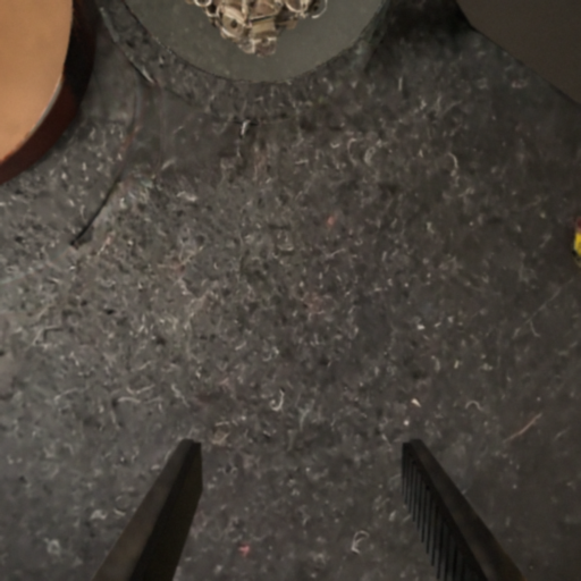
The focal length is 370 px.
How far the fingers are from the metal hanger seen at x=240, y=13, in mm? Reply in plain English.
Around 248 mm, I'd say.

left/right distance from the fingertips to point x=554, y=263
(in mm) Reply in plain English.
I'd say 204 mm to the right.

How far do I need to slide sideways to line up with point x=215, y=13, in mm? Reply in plain English.
Looks like 52 mm to the left.

What is the remaining forward travel for the fingers to reach point x=215, y=13, in mm? Reply in plain English.
It's 119 mm.

How far forward is point x=554, y=263, measured from the fingertips along where the gripper points, in mm? Reply in plain English.
152 mm forward.

How far does point x=295, y=429 sit from the gripper fingertips, in mm? Reply in plain English.
173 mm in a straight line.

